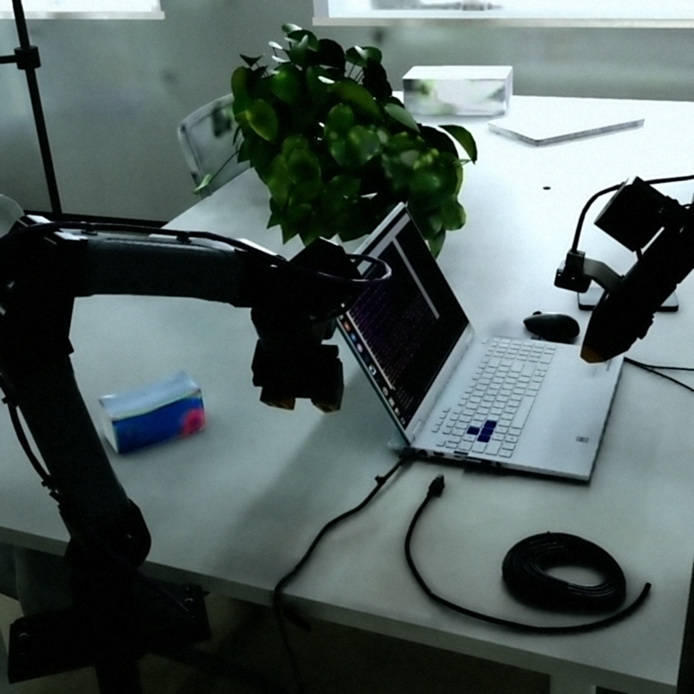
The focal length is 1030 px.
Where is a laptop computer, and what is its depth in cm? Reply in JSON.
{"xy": [405, 334], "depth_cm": 146.1}
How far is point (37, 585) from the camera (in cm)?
169.7
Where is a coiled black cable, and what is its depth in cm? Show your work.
Pixel: (546, 552)
Opposite edges: (502, 563), (625, 578)
Apparent size = sqrt((625 - 502)^2 + (578 - 563)^2) = 124 px
Physical size: about 13.3 cm
Depth = focal length * physical size / apparent size = 1030 * 13.3 / 124 = 110.5 cm
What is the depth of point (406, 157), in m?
1.72
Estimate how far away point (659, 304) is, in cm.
124.9
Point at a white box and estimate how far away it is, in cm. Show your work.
Pixel: (446, 95)
Opposite edges: (402, 90), (512, 90)
Apparent size = 512 - 402 = 110 px
Physical size: about 31.9 cm
Depth = focal length * physical size / apparent size = 1030 * 31.9 / 110 = 298.7 cm
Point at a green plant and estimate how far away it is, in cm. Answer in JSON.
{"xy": [350, 215], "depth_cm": 168.4}
